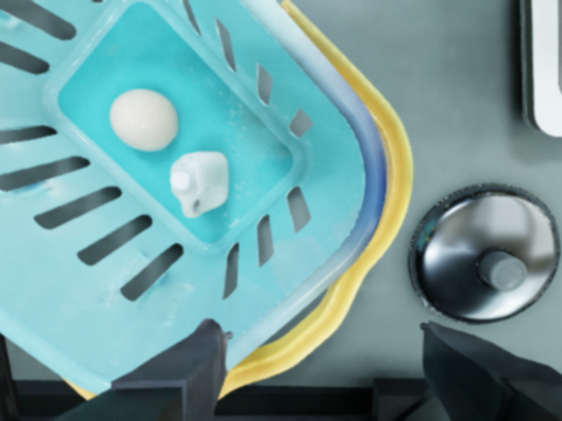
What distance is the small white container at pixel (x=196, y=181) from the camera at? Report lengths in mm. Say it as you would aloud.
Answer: one hundred ninety-six millimetres
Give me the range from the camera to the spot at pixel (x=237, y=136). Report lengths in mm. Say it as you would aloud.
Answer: two hundred forty-nine millimetres
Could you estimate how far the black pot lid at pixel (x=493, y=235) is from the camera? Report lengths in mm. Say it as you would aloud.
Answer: two hundred forty millimetres
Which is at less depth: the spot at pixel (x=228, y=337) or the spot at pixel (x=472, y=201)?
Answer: the spot at pixel (x=228, y=337)
